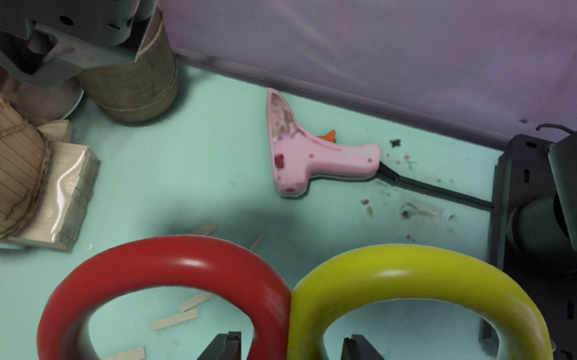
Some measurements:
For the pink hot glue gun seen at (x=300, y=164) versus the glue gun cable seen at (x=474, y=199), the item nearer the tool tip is the pink hot glue gun.
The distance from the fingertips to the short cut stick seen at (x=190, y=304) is 11.4 inches.
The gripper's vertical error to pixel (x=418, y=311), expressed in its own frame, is 7.1 inches down.
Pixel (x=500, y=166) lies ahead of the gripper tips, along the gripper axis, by 12.4 inches.
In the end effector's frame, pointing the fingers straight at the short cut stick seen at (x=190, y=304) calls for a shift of 3.5 inches left and 6.6 inches down.
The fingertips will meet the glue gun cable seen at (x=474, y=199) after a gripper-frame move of 7.0 inches right, 4.1 inches down and 11.7 inches forward.
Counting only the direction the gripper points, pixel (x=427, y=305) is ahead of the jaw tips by 9.1 inches.
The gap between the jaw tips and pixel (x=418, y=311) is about 12.2 inches.
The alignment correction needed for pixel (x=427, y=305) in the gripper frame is 4.8 inches right and 7.0 inches down.
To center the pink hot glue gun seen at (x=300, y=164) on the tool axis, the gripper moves 0.3 inches right and 2.7 inches down.
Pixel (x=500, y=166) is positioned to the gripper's right.
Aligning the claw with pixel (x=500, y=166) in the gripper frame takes 8.1 inches right and 3.0 inches down.
